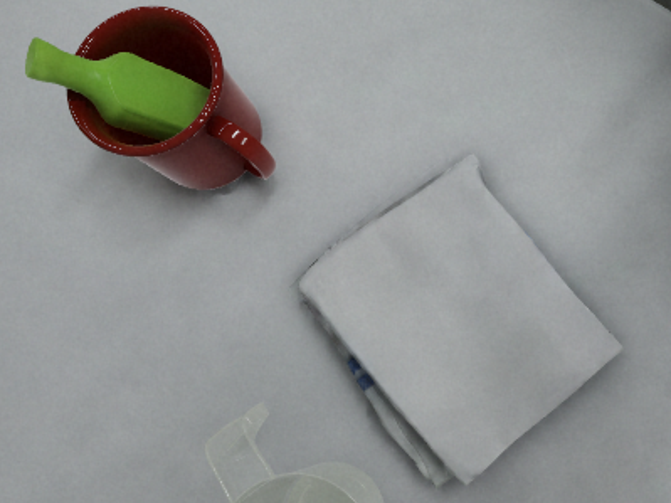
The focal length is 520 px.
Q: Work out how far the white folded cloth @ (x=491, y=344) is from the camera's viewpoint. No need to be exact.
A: about 31 cm
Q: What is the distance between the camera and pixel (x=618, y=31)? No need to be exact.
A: about 35 cm
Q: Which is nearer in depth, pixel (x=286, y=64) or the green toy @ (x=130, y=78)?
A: the green toy @ (x=130, y=78)
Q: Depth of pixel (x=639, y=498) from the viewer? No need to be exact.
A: about 28 cm
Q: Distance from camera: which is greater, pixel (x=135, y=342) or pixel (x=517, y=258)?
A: pixel (x=135, y=342)
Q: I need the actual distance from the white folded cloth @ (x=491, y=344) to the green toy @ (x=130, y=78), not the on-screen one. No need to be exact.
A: about 26 cm
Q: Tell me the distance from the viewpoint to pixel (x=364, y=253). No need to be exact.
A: about 34 cm
